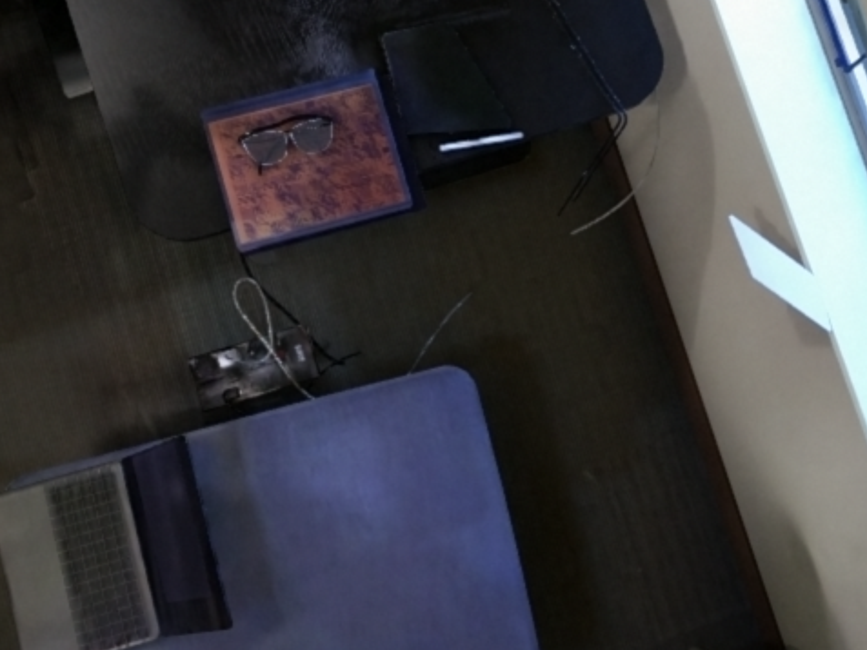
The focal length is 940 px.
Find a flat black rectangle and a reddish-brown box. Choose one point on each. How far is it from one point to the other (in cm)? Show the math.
Flat black rectangle: pixel (431, 64), depth ≈ 133.9 cm
Reddish-brown box: pixel (262, 202), depth ≈ 124.9 cm
Offset across the image ≈ 30.1 cm
Depth offset = 133.9 - 124.9 = 9.0 cm
Distance = sqrt(offset across the image^2 + depth offset^2) = sqrt(30.1^2 + 9.0^2) = 31.4 cm
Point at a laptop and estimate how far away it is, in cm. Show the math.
Pixel: (113, 551)
Edges: (85, 468), (128, 648)
Size in pixels = sqrt((128 - 85)^2 + (648 - 468)^2) = 185 px
True size ≈ 28.9 cm
Distance = focal length * true size / size in pixels = 940 * 28.9 / 185 = 146.8 cm
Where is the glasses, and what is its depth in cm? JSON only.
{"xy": [262, 142], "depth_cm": 124.0}
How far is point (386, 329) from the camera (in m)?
2.02
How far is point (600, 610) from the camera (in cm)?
199.1
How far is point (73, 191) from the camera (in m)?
1.99
